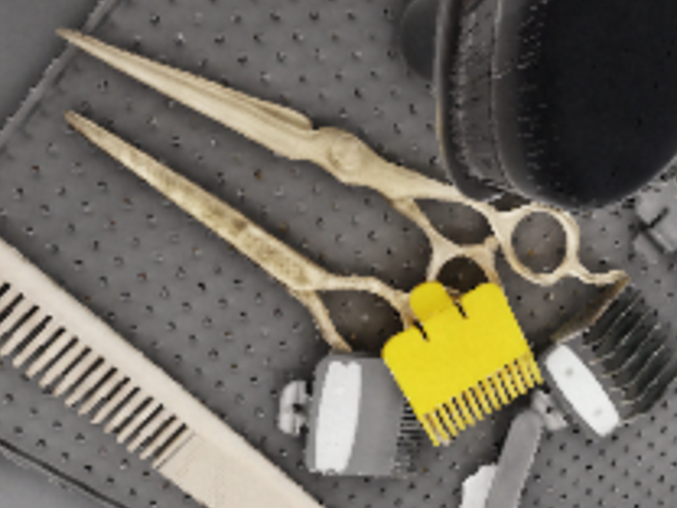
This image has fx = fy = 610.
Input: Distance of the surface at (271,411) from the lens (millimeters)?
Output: Around 216 millimeters.
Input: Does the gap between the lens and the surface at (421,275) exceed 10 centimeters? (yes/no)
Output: Yes.
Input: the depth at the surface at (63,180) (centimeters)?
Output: Around 20.3 centimeters.
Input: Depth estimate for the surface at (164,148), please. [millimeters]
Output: Around 204 millimeters.
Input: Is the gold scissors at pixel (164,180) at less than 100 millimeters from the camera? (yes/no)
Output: No.
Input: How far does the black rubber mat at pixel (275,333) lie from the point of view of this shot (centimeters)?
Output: Around 21.3 centimeters.
